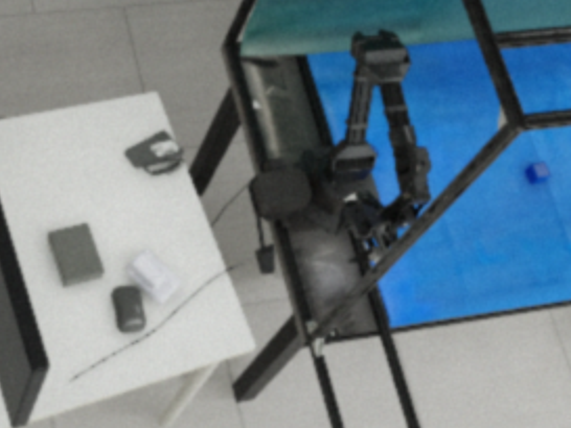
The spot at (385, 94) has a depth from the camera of 2.54 meters.
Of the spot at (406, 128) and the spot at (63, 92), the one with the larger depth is the spot at (63, 92).
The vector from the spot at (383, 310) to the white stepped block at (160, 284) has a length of 0.50 meters.
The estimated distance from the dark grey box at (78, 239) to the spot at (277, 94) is 0.62 meters.
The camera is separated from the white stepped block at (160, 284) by 2.69 meters.
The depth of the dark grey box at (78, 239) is 2.69 meters.
